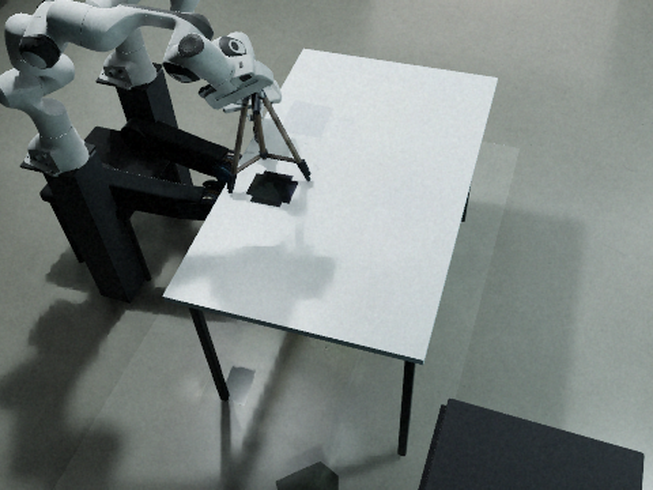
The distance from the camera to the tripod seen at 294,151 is 2.3 m.
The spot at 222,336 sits 2.9 m from the camera.
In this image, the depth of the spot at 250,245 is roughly 2.2 m.
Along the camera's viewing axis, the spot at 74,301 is 3.0 m out.
